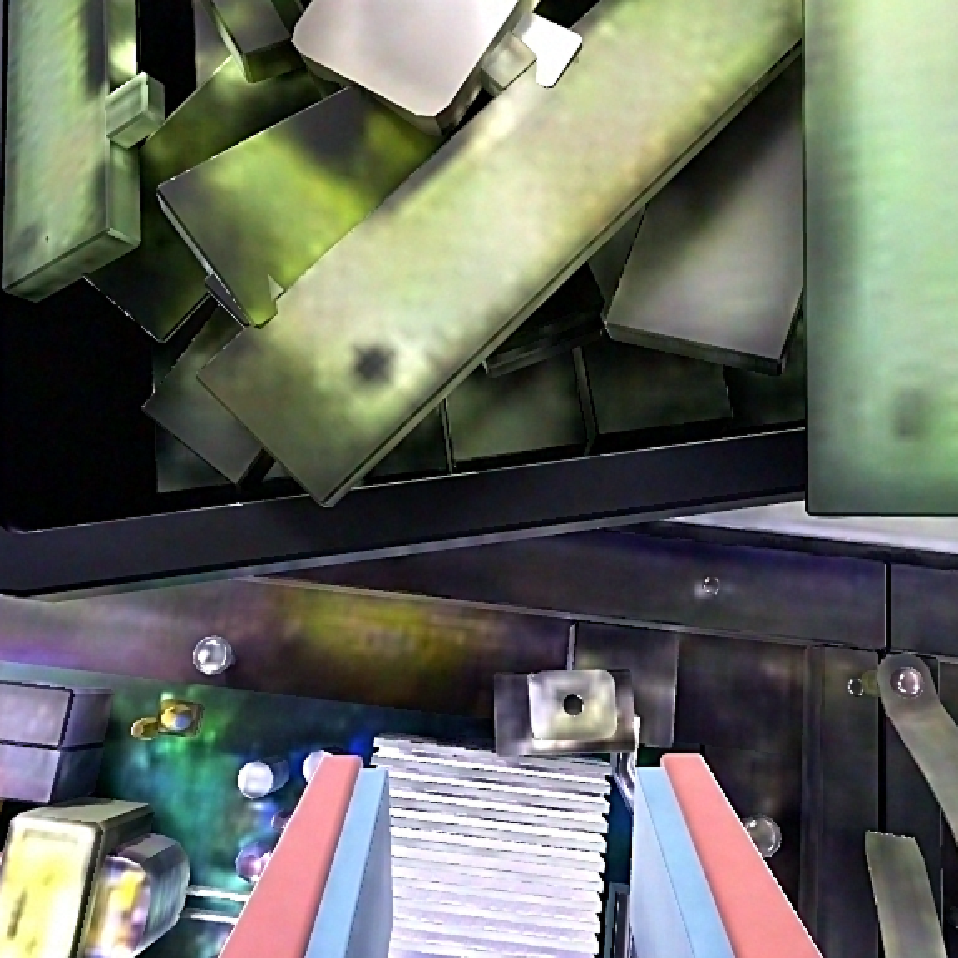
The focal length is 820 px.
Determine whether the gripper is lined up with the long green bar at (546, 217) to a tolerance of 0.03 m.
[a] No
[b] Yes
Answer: [a] No
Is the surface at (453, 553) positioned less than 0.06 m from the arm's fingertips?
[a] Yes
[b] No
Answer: [b] No
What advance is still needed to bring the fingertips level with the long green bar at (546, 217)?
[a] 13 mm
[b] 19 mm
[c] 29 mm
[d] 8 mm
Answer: [c] 29 mm
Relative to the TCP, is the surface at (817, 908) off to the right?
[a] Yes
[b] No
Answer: [a] Yes
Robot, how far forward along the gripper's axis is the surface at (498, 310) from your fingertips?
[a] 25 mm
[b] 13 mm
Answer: [a] 25 mm
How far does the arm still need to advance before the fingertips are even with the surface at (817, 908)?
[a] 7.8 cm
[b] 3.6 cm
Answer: [a] 7.8 cm
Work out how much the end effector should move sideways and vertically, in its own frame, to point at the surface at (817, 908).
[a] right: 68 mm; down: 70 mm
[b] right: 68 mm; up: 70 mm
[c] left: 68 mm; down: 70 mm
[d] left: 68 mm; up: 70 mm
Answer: [a] right: 68 mm; down: 70 mm
